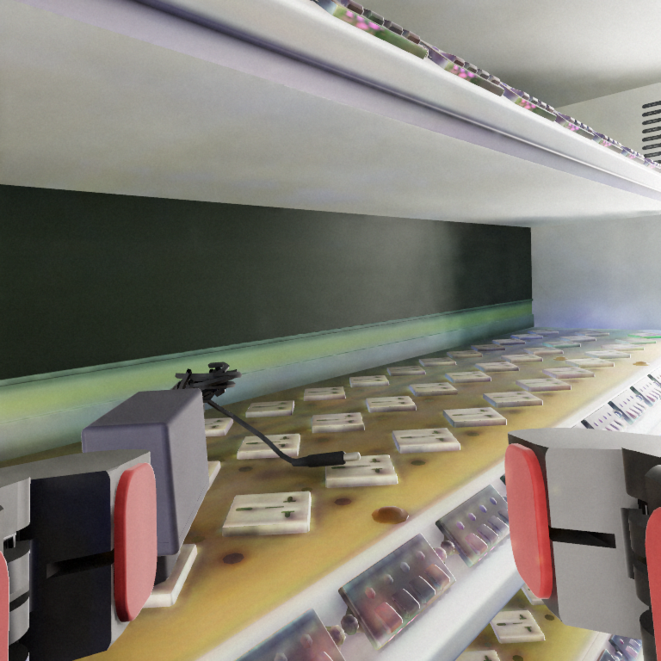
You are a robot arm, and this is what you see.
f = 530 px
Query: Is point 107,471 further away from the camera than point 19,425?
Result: no
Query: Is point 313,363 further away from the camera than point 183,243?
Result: yes
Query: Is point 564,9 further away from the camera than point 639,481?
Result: yes
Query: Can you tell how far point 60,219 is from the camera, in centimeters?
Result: 43.3 cm
